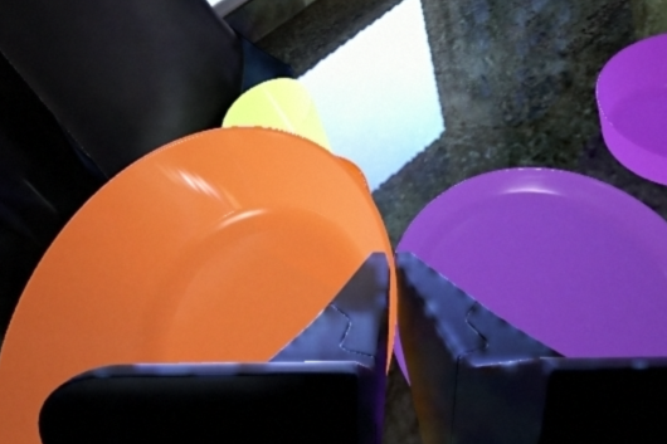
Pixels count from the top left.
How far must the fingertips go to be at the purple bowl located at 665,117, in cm? Just the number. 30.2
